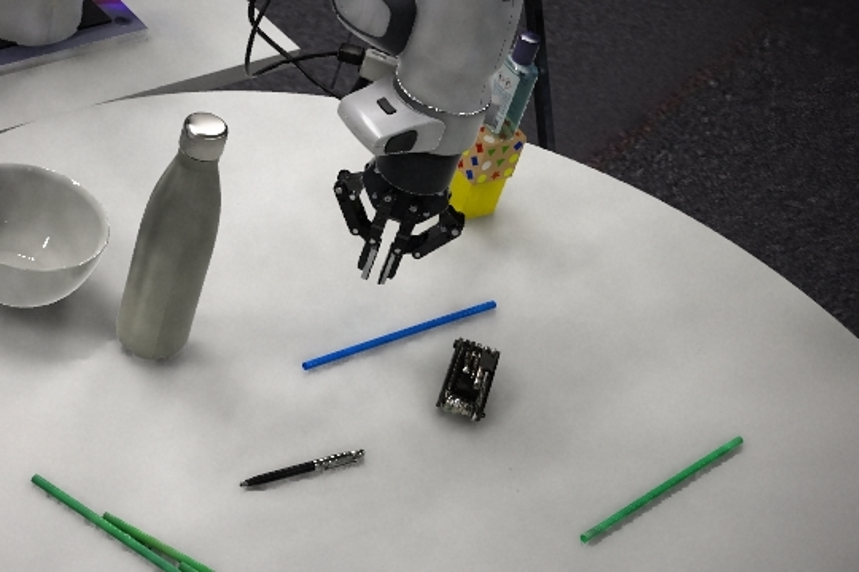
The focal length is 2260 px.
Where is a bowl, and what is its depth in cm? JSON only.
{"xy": [45, 240], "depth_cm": 213.9}
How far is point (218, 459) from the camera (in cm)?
200.9
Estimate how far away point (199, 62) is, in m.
2.475
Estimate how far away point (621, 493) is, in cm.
212.1
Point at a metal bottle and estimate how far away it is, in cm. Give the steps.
Pixel: (174, 282)
Edge pixels: (135, 247), (208, 265)
Size in the image = sqrt((208 - 135)^2 + (265 - 247)^2) = 75 px
Physical size ≈ 6.7 cm
Depth = focal length * physical size / size in the image = 2260 * 6.7 / 75 = 201.9 cm
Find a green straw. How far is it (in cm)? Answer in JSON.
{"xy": [659, 490], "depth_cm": 212.7}
